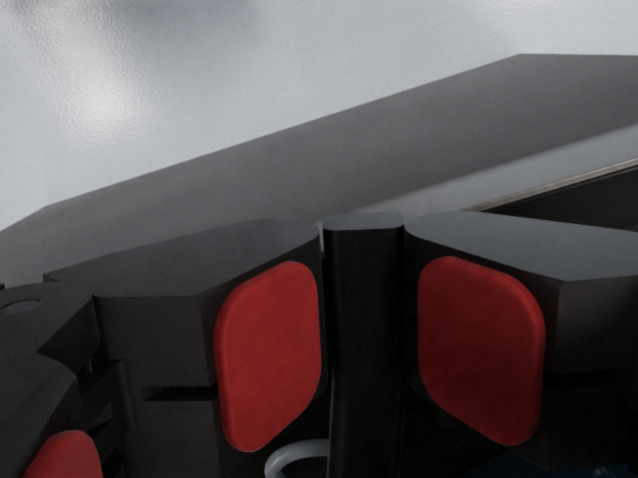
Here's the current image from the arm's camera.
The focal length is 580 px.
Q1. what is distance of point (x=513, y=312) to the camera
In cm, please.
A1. 10.1

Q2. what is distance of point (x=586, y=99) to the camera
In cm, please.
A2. 39.4

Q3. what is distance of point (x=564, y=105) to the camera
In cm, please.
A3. 39.8

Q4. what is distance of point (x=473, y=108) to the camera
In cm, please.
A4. 50.2

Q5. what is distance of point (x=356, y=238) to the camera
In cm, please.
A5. 13.2

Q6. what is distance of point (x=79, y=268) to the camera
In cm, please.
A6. 11.4

